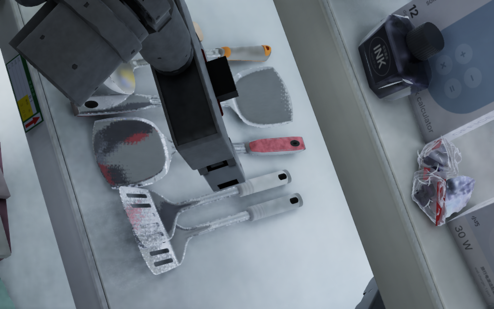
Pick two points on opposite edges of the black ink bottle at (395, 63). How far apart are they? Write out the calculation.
Physical span ≈ 6.6 cm
Edges: (381, 20), (406, 95)
Apparent span = √((406 − 381)² + (95 − 20)²) = 79 px
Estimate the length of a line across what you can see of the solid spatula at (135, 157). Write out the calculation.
Physical span ≈ 8.9 cm
Edges: (131, 116), (139, 187)
Apparent span = √((139 − 131)² + (187 − 116)²) = 71 px
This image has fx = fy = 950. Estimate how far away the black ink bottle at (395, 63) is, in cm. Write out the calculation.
Distance from the camera = focal length × physical span / apparent span = 950 × 6.6 / 79 = 79.4 cm
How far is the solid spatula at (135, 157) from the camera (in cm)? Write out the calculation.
Distance from the camera = focal length × physical span / apparent span = 950 × 8.9 / 71 = 119.1 cm
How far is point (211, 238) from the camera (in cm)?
119.5
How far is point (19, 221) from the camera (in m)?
1.59
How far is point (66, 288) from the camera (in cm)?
159.7
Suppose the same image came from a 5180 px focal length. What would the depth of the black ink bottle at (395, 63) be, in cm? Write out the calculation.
Distance from the camera = focal length × physical span / apparent span = 5180 × 6.6 / 79 = 432.8 cm
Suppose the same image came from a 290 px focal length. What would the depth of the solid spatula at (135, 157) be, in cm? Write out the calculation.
Distance from the camera = focal length × physical span / apparent span = 290 × 8.9 / 71 = 36.4 cm
